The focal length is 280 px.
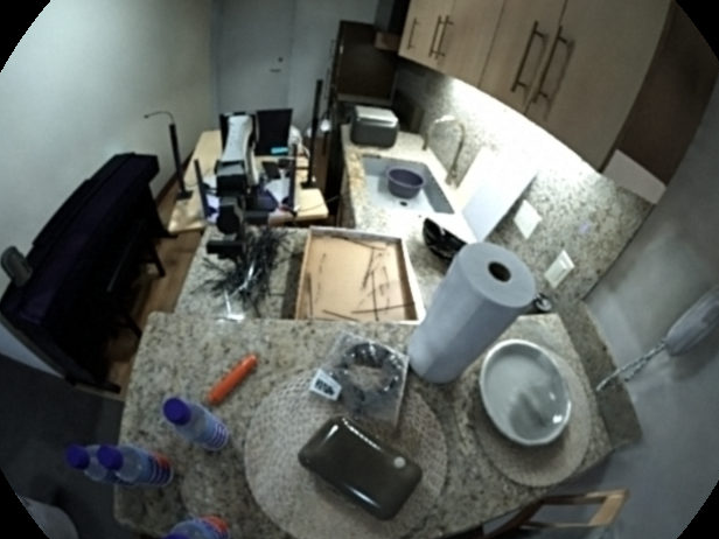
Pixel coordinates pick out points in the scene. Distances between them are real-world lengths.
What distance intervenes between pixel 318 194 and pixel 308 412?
3.386 ft

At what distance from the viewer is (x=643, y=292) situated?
46.4cm

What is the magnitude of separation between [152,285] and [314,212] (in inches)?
56.79

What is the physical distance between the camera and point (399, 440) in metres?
0.467

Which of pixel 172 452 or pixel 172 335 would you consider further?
pixel 172 335

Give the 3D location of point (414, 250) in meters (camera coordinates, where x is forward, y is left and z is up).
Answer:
(1.034, -0.204, 0.071)

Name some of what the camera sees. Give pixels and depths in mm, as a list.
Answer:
- cutting board (516, 176): 945 mm
- paper towel roll (462, 317): 413 mm
- round dish (530, 398): 546 mm
- black furniture (100, 277): 1076 mm
- cardboard box (354, 259): 948 mm
- cabinet door (473, 19): 664 mm

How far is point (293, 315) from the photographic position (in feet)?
2.509

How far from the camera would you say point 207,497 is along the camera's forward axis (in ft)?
1.089

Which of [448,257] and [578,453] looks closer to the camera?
[578,453]

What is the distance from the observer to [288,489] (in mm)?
375

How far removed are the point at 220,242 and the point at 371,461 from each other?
0.533m

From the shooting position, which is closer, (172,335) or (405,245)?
(172,335)

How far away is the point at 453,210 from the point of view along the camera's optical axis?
1297 millimetres

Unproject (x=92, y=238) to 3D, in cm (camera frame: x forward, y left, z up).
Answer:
(98.8, 135.1, 15.8)

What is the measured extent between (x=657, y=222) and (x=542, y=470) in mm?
655

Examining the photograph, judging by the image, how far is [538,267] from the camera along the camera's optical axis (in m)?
0.867

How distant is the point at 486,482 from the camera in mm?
416
